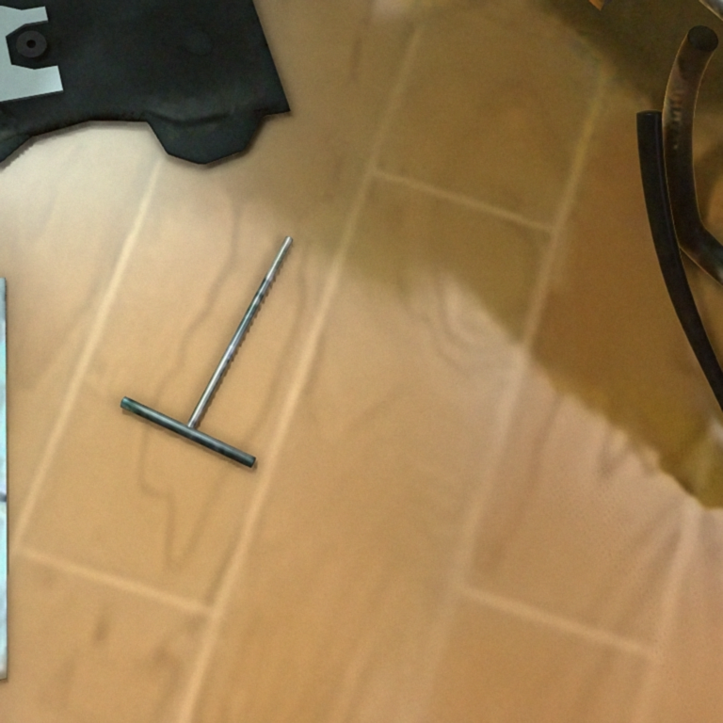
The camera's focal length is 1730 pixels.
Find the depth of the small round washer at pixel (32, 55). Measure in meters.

~1.27 metres.

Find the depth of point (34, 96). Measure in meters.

~1.27 metres.

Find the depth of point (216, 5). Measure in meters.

~1.31 metres.

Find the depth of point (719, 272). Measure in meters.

~1.27 metres.

